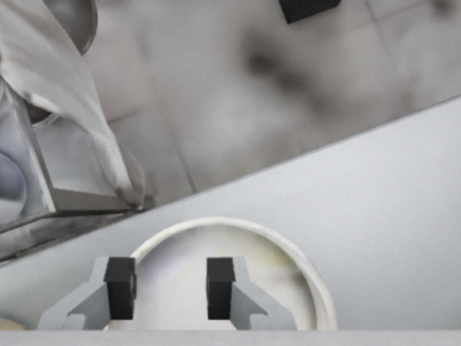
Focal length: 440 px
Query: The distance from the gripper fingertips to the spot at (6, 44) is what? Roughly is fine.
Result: 30 centimetres
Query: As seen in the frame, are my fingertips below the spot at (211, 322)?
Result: no
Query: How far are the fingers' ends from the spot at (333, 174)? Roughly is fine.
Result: 19 centimetres
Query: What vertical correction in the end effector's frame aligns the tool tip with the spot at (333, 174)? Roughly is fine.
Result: down by 3 centimetres
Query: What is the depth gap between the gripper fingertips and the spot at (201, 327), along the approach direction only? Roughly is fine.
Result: 5 centimetres
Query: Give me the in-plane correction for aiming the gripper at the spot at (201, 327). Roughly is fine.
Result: right by 1 centimetre; down by 8 centimetres
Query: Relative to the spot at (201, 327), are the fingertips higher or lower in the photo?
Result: higher
